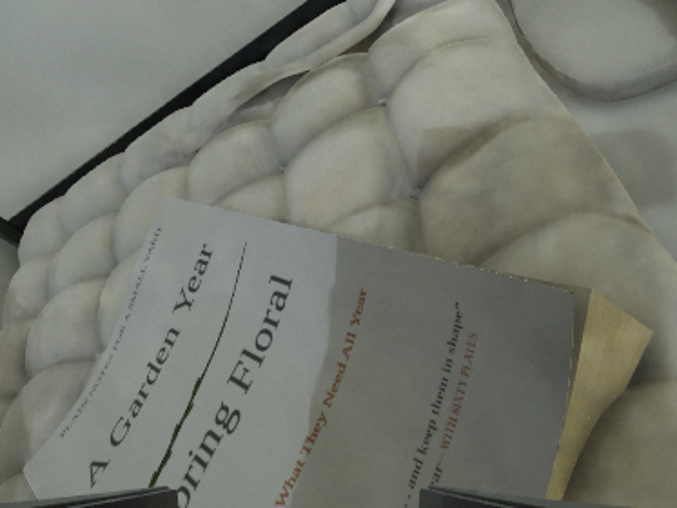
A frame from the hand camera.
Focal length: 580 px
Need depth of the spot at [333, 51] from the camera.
Approx. 0.322 metres.
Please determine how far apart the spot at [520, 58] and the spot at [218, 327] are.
Approx. 0.182 metres.
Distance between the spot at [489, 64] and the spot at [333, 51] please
Approx. 0.100 metres.
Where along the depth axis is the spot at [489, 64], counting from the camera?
Approx. 0.258 metres.
